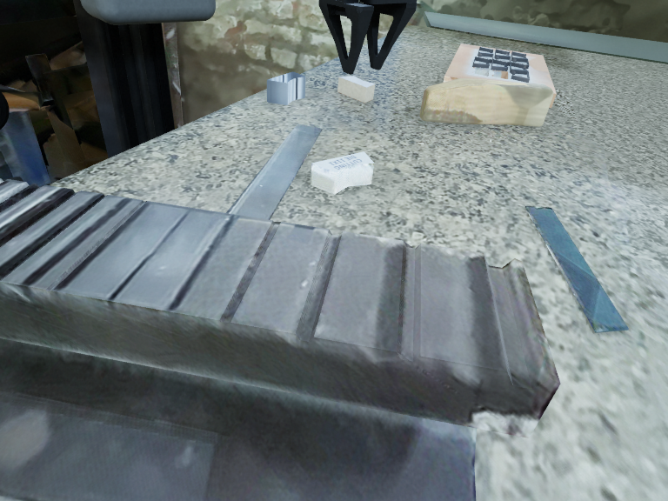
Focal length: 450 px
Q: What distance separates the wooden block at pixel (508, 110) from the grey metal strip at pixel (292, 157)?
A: 25.9 cm
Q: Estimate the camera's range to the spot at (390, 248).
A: 16.0 cm
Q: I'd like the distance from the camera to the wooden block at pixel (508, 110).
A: 48.3 cm
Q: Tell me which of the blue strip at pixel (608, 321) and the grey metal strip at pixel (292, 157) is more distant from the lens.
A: the grey metal strip
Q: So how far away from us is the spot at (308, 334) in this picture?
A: 12.5 cm
